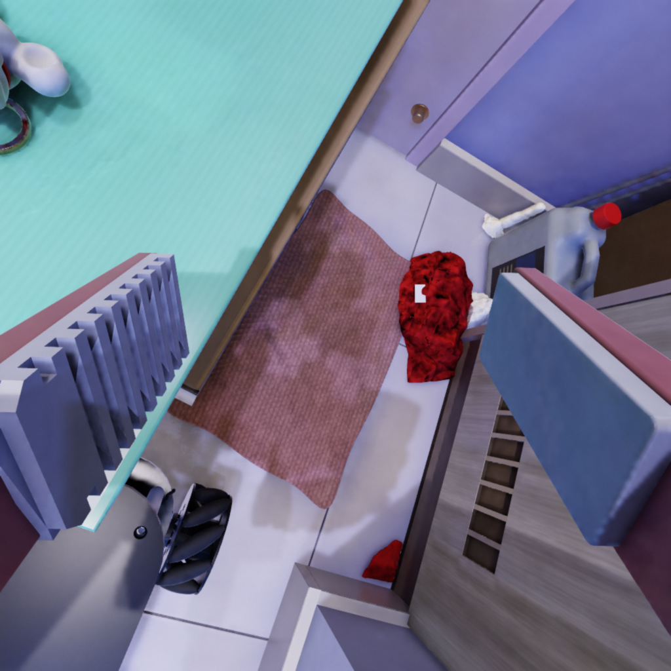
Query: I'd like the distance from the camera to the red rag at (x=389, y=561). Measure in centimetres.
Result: ~77.8 centimetres
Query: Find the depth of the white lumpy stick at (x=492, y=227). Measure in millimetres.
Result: ~992 millimetres
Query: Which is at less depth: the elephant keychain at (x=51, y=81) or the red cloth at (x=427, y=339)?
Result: the elephant keychain
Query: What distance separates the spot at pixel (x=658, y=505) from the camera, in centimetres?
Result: ~3.9 centimetres
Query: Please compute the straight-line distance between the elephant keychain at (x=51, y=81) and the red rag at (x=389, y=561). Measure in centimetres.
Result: ~85.0 centimetres
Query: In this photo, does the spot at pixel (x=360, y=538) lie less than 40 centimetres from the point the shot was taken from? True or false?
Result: false
